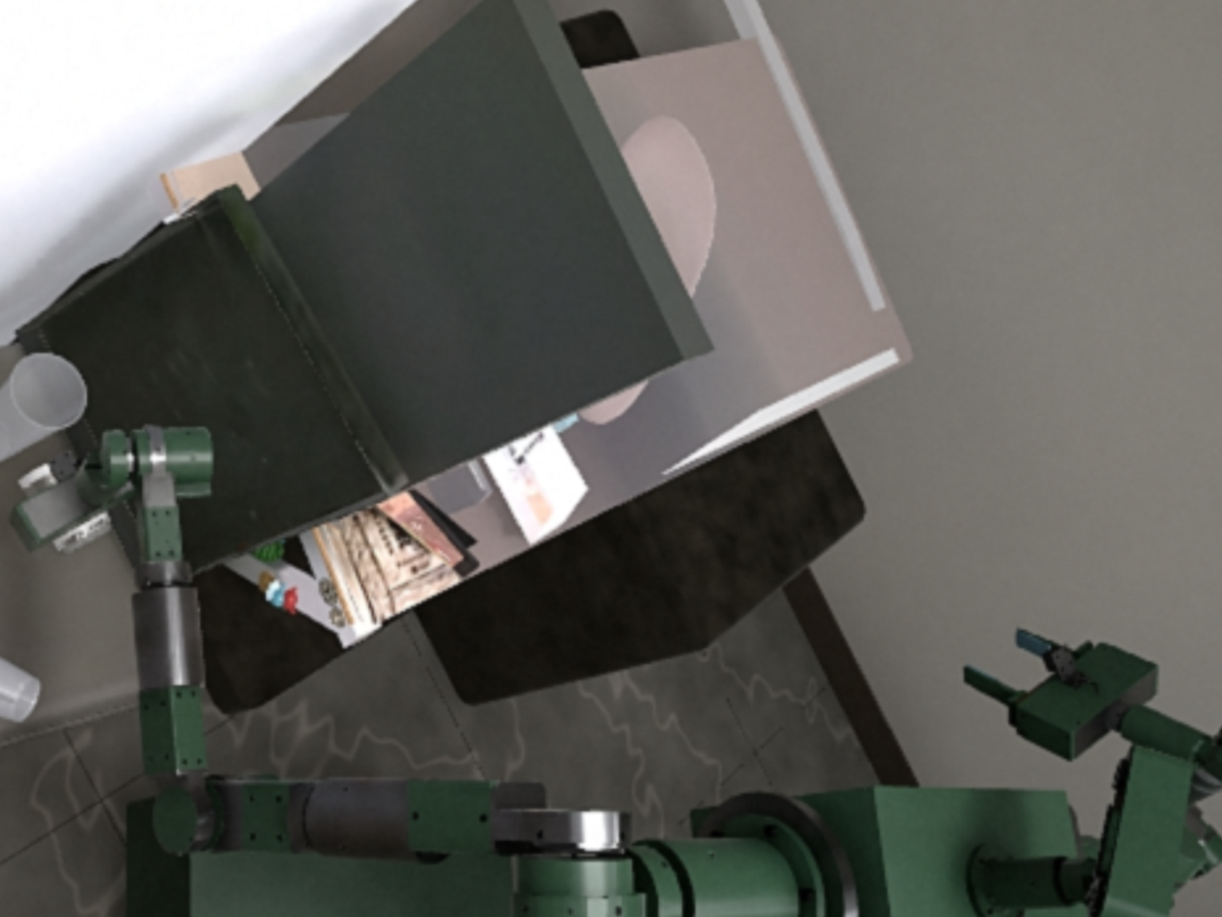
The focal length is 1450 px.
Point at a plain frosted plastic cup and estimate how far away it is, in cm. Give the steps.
Pixel: (22, 404)
Edge pixels: (0, 389), (46, 435)
Apparent span = sqrt((46 - 0)**2 + (435 - 389)**2) = 65 px
Real span ~ 6.6 cm
Distance = focal length * real span / apparent span = 1450 * 6.6 / 65 = 147.2 cm
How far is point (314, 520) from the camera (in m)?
1.51
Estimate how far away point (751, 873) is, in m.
1.10
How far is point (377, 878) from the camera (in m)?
1.94
